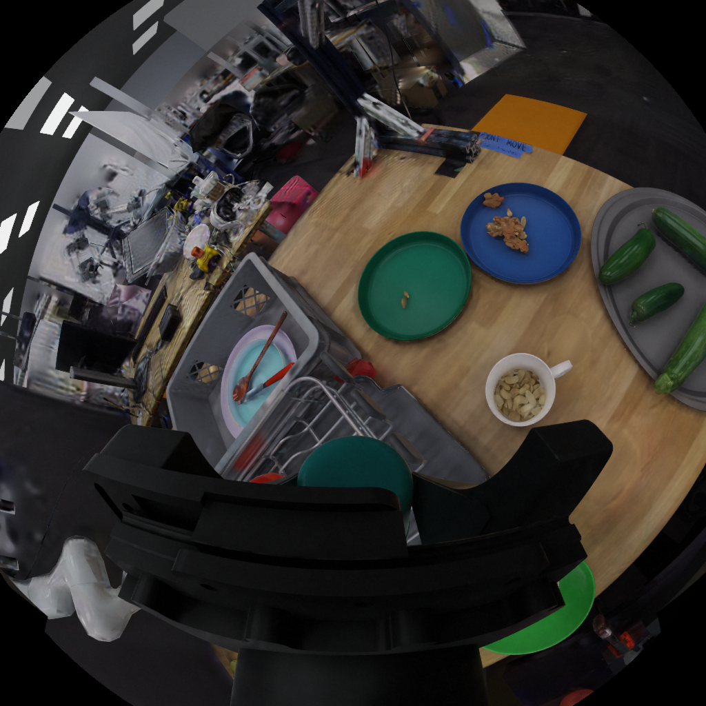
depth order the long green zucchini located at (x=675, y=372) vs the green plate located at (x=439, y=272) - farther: the green plate
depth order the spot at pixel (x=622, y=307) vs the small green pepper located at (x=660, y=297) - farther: the spot at pixel (x=622, y=307)
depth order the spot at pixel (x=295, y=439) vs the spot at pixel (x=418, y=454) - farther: the spot at pixel (x=295, y=439)
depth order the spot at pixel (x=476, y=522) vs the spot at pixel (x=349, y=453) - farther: the spot at pixel (x=349, y=453)
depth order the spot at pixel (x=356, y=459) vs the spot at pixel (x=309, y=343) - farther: the spot at pixel (x=309, y=343)
